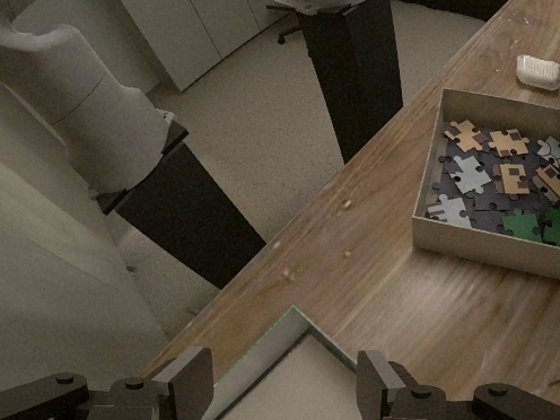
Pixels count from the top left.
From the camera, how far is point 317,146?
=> 156.5cm
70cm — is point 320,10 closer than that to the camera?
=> yes
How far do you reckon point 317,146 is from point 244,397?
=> 141.5cm
